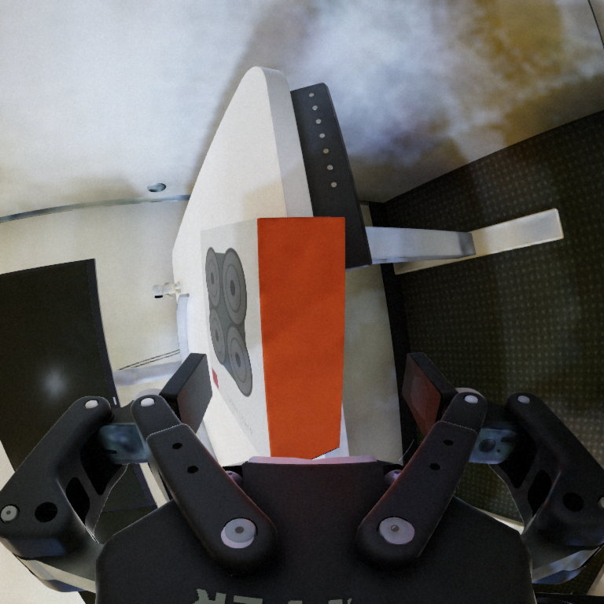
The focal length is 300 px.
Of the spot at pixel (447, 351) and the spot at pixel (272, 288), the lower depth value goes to the spot at pixel (272, 288).
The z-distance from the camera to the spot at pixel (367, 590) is 3.0 cm.
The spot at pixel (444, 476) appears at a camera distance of 4.7 cm.
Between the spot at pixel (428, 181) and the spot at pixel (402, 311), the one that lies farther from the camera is the spot at pixel (402, 311).
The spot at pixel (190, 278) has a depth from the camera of 52.3 cm.
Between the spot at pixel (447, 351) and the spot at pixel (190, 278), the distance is 100.1 cm.
